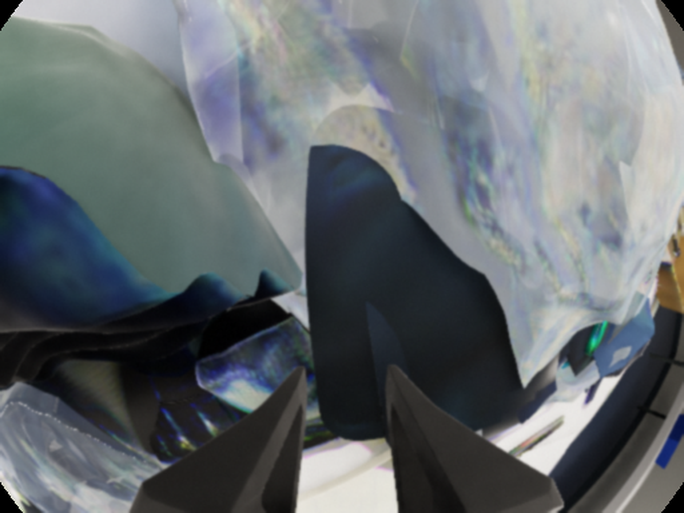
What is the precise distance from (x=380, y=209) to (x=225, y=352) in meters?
0.096

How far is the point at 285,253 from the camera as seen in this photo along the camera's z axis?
8.6 cm

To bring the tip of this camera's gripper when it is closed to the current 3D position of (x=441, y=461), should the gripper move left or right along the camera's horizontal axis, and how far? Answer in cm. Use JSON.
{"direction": "right", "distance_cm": 1.8}

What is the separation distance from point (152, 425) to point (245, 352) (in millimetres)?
109

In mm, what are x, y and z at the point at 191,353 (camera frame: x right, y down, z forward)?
(-86, 55, 139)

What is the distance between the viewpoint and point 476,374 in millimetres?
142

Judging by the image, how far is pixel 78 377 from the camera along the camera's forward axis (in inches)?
4.85

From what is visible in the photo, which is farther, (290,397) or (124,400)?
(124,400)

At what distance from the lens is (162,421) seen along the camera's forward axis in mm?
137

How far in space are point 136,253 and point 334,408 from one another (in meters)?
0.127

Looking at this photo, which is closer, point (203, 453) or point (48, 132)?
point (48, 132)

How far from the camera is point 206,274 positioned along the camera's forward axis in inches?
1.59

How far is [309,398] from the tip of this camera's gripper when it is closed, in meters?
0.050

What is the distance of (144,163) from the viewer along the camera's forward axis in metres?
0.041

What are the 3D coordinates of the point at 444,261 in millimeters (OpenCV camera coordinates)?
(50, 2, 132)

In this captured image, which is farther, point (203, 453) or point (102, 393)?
point (102, 393)

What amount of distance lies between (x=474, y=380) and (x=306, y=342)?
101mm

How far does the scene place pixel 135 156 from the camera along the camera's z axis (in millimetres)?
38

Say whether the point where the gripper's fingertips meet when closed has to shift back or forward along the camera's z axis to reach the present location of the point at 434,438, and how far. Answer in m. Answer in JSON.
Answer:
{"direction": "back", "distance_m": 0.052}

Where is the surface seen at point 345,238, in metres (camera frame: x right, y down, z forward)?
(0.001, -0.007, 0.113)

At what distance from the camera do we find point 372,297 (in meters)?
0.123

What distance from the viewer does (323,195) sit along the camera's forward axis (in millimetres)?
105

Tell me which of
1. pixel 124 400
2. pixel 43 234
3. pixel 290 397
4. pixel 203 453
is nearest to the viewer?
pixel 43 234

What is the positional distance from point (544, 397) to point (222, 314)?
9.09 inches

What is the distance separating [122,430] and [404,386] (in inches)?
7.99

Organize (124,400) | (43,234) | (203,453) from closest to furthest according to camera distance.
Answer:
(43,234) < (203,453) < (124,400)

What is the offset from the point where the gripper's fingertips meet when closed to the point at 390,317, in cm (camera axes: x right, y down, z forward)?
(2.1, -1.9, 2.3)
